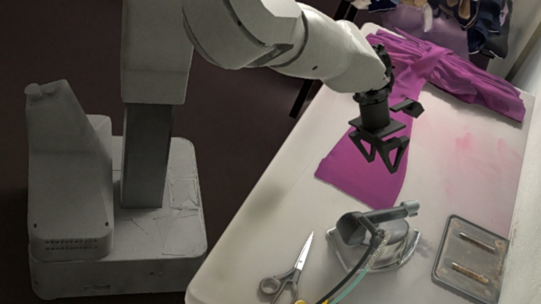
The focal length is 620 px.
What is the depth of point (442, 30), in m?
2.13
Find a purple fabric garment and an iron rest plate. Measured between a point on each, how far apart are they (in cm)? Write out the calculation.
Purple fabric garment: at (490, 88), depth ≈ 181.9 cm
Iron rest plate: at (462, 270), depth ≈ 140.0 cm
Difference in the image plane ≈ 50.3 cm
Depth difference = 181.9 - 140.0 = 41.9 cm
Total distance = √(difference in the image plane² + depth difference²) = √(50.3² + 41.9²) = 65.5 cm
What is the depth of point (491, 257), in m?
1.45
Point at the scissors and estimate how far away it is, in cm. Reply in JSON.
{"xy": [297, 268], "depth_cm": 129.2}
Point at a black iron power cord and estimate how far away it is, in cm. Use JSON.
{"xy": [369, 224], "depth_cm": 120.0}
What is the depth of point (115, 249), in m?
1.79
